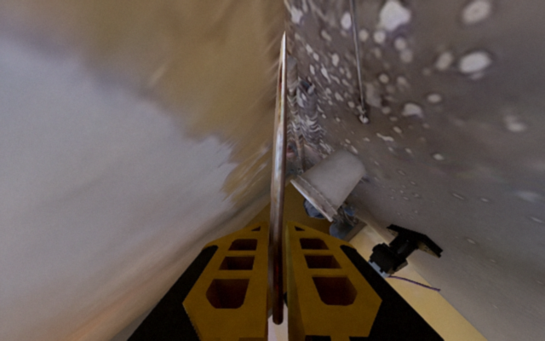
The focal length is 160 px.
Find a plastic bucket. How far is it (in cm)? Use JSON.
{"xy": [325, 180], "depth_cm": 46.0}
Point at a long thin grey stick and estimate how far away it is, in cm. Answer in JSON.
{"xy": [352, 24], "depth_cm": 20.4}
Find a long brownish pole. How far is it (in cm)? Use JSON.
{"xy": [291, 67], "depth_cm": 35.2}
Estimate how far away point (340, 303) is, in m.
0.052
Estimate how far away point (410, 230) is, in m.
0.567
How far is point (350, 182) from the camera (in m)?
0.467
